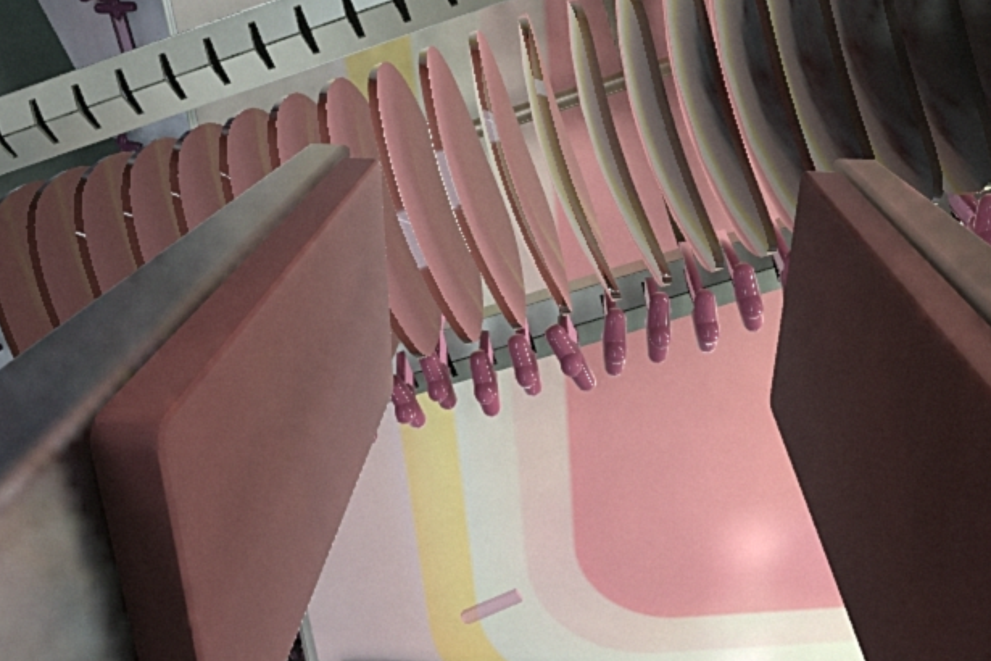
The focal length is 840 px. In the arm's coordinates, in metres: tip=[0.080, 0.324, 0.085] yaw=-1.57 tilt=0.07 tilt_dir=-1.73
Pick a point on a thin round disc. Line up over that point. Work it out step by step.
Thin round disc: pixel (709, 137)
Spot straight below the gripper: (539, 22)
Gap right in the picture ~ 0.030 m
Gap up in the picture ~ -0.010 m
Picture right, in the arm's axes = (cos(yaw), sin(yaw)) = (cos(-1.57), sin(-1.57)) = (0.001, -1.000)
Picture up, in the arm's axes = (-sin(yaw), cos(yaw)) = (1.000, 0.001)
Move = gap right * picture right + gap up * picture up = 0.030 * (0.001, -1.000) + (-0.010) * (1.000, 0.001) = (-0.010, -0.030) m
New position = tip + move = (0.080, 0.324) + (-0.010, -0.030) = (0.070, 0.294) m
Distance to move = sqrt((-0.010)**2 + (-0.030)**2) = 0.032 m
Lined up before moving (within 0.02 m)? 0.032 >= 0.02, so no
